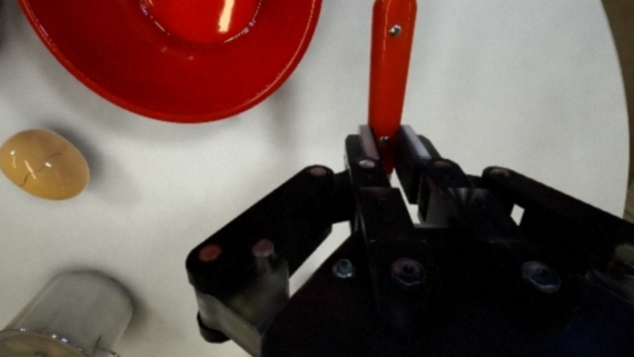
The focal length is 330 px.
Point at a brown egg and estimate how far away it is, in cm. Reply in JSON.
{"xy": [20, 157], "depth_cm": 23.3}
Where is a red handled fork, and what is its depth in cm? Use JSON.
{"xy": [397, 8], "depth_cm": 13.2}
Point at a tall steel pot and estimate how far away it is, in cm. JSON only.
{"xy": [96, 300], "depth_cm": 30.8}
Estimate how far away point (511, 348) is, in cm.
6.1
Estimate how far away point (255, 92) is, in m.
0.195
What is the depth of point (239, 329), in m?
0.076
